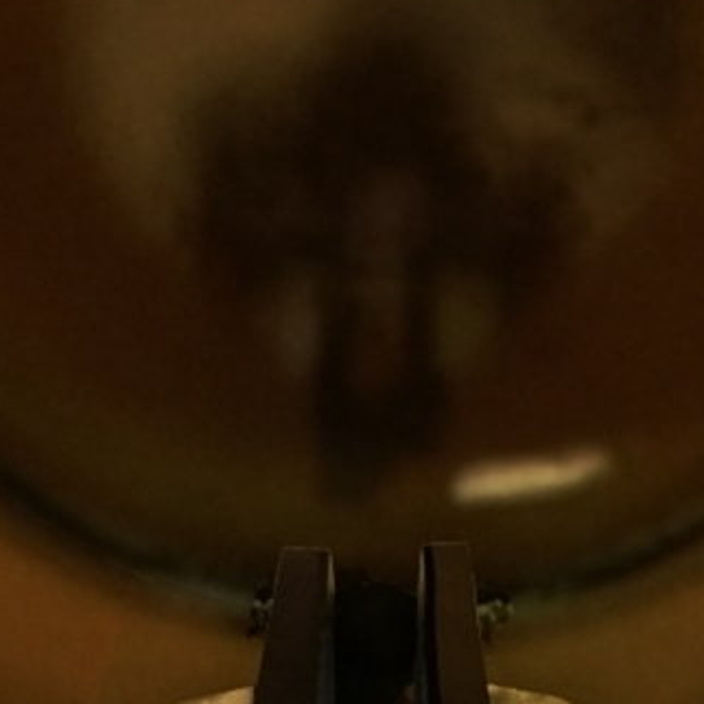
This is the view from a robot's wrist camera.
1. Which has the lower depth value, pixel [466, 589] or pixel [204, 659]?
Pixel [466, 589].
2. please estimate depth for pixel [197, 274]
2.9 inches.
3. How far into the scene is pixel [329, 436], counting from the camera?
3.6 inches.
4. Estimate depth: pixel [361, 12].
2.1 inches.
